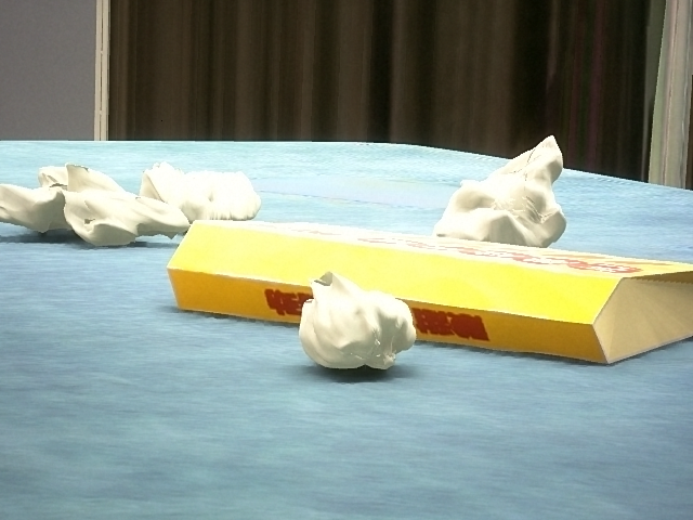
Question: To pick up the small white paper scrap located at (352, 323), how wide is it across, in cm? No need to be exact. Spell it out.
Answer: Two centimetres.

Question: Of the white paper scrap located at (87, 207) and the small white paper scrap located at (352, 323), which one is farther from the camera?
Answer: The white paper scrap.

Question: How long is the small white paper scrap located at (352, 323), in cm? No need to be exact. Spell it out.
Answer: Three centimetres.

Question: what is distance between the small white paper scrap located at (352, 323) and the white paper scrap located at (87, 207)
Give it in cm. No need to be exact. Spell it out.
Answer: Thirty centimetres.

